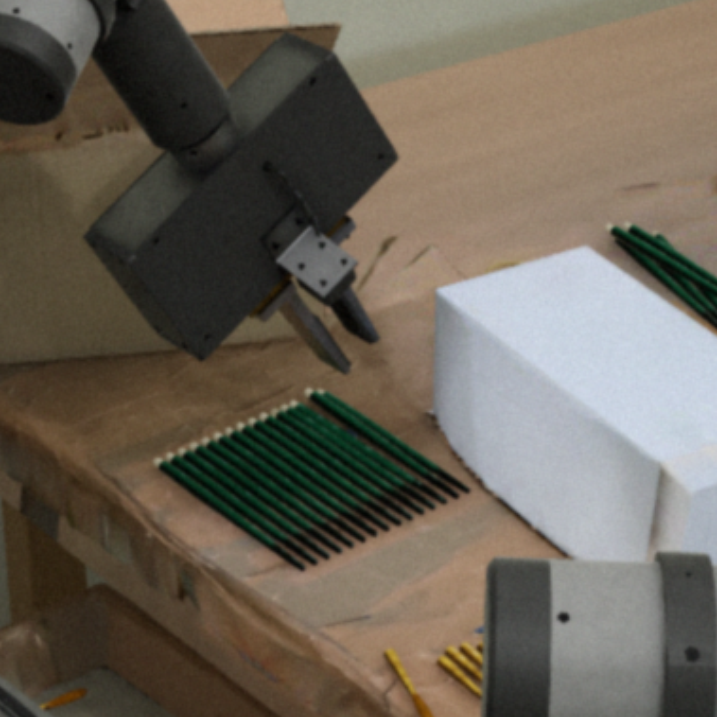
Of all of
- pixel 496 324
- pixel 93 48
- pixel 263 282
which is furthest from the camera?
pixel 496 324

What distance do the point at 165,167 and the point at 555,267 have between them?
290mm

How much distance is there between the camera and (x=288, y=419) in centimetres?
157.3

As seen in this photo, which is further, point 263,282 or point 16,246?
point 16,246

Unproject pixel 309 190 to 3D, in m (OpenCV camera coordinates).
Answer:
(-0.026, -0.089, 1.405)

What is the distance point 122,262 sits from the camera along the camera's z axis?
1355 mm

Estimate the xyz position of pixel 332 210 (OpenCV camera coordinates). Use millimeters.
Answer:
(-14, -79, 1420)

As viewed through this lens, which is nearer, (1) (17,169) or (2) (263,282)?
(2) (263,282)

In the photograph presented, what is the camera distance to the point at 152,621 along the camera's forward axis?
1.67m

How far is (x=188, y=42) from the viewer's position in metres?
1.33

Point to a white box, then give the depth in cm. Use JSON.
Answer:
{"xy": [695, 447], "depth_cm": 140.5}

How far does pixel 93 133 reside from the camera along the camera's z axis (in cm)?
155.9

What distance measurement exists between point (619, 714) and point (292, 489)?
31.09 inches

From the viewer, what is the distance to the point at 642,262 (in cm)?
174.6

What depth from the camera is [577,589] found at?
2.425 feet

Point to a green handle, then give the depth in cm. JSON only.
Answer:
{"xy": [301, 454], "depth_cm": 154.1}

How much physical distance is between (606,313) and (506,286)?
0.209 feet

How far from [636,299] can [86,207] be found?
332 mm

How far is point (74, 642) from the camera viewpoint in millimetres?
1696
